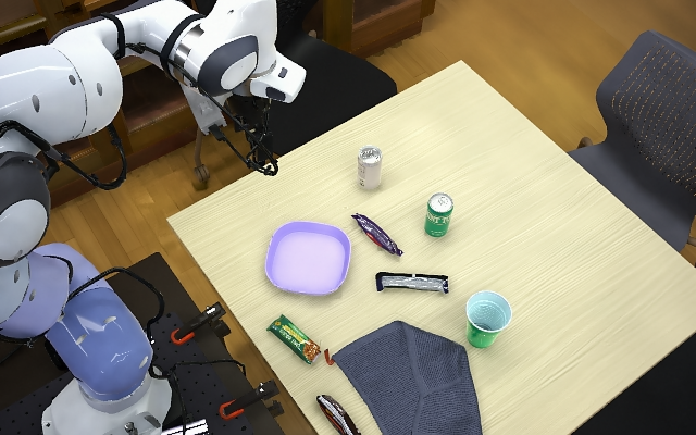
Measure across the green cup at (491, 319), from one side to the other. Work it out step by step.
Real size ≈ 8.9 cm
Edge pixels: (467, 319), (510, 319)
Apparent size = 510 - 467 = 43 px
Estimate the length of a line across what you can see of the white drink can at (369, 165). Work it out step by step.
Real size ≈ 10.8 cm
Edge pixels: (367, 188), (371, 144)
Apparent size = √((371 - 367)² + (188 - 144)²) = 44 px
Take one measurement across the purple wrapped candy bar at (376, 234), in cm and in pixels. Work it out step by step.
Real size ≈ 14.2 cm
Edge pixels: (355, 213), (397, 255)
Apparent size = √((397 - 355)² + (255 - 213)²) = 59 px
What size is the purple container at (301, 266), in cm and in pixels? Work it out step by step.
Real size ≈ 18.3 cm
Edge pixels: (267, 251), (348, 264)
Apparent size = √((348 - 267)² + (264 - 251)²) = 82 px
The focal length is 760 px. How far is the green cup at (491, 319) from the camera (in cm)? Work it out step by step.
Distance = focal length · real size / apparent size = 760 · 8.9 / 43 = 157.3 cm
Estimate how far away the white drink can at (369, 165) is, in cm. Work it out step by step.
Distance = focal length · real size / apparent size = 760 · 10.8 / 44 = 186.5 cm
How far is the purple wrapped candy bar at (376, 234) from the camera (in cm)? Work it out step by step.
Distance = focal length · real size / apparent size = 760 · 14.2 / 59 = 182.9 cm
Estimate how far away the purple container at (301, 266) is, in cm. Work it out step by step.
Distance = focal length · real size / apparent size = 760 · 18.3 / 82 = 169.6 cm
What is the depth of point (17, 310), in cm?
88.7
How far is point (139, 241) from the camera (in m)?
2.547
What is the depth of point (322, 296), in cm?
165.1
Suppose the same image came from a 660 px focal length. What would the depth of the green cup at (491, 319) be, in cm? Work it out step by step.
Distance = focal length · real size / apparent size = 660 · 8.9 / 43 = 136.6 cm
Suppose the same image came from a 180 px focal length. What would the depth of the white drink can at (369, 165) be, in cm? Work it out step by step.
Distance = focal length · real size / apparent size = 180 · 10.8 / 44 = 44.2 cm
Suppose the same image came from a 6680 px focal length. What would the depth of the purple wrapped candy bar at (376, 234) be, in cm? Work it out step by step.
Distance = focal length · real size / apparent size = 6680 · 14.2 / 59 = 1607.7 cm
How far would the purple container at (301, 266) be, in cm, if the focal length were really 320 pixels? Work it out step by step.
Distance = focal length · real size / apparent size = 320 · 18.3 / 82 = 71.4 cm
